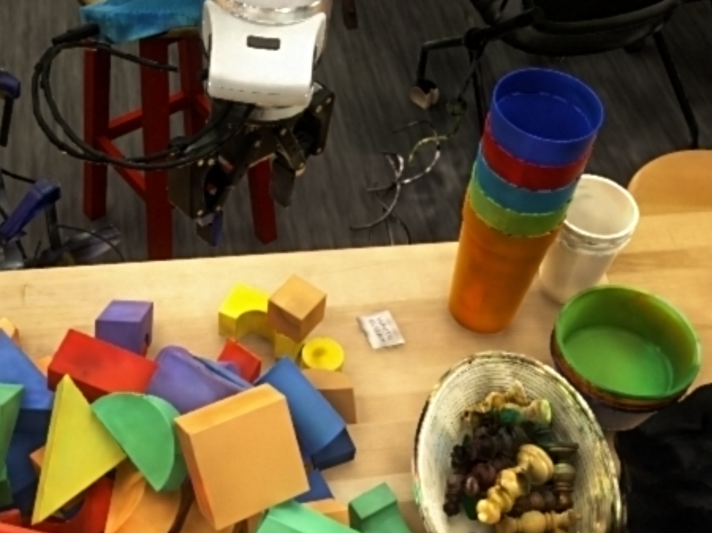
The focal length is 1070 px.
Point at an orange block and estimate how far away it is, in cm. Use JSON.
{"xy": [299, 320], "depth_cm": 91.2}
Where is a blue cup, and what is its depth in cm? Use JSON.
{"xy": [545, 114], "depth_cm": 90.6}
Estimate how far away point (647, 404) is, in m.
0.902
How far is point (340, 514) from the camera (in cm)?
81.4
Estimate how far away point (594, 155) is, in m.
2.672
